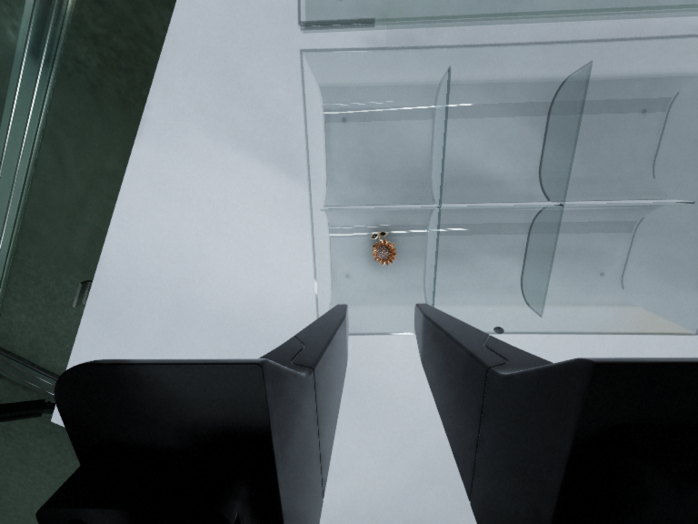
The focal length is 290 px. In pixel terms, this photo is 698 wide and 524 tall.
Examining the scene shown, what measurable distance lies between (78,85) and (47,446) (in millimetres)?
1288

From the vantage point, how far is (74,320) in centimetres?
93.2

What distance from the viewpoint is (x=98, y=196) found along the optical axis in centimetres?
81.0

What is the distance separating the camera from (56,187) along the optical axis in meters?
0.81

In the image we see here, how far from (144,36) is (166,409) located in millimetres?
977

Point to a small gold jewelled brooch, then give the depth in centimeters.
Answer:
(384, 252), 16.2 centimeters

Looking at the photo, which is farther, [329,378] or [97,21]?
[97,21]

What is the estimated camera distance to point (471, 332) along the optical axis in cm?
7.6

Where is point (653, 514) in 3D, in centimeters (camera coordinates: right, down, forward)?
(3.3, 2.7, 3.1)

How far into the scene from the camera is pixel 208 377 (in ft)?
0.12

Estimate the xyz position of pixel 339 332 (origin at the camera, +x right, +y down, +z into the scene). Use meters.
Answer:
(-0.003, 0.020, 0.084)

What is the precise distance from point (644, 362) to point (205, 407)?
0.178 feet

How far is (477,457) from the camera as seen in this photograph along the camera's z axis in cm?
6.3

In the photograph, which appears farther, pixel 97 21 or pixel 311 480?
pixel 97 21

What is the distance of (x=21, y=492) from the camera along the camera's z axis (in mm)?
1182

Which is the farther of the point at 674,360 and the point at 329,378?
the point at 329,378

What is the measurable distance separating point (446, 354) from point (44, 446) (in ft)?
5.59

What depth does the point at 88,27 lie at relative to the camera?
692 mm
